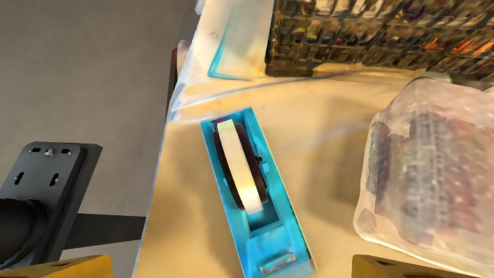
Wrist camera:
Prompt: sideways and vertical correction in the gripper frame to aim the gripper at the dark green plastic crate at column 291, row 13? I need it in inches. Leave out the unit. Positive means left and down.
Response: -1.7, -7.2

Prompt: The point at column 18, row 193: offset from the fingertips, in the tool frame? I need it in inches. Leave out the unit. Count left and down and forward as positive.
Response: +10.3, +0.8, +5.1

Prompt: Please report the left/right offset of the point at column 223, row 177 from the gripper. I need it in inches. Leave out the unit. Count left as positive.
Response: +1.0

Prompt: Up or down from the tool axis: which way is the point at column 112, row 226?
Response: down

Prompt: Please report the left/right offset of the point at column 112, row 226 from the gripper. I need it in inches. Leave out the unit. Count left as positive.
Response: +9.1

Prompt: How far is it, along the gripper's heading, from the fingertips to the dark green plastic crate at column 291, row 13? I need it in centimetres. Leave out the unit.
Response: 16.6

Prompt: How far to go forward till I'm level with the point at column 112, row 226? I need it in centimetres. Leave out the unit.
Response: 20.8

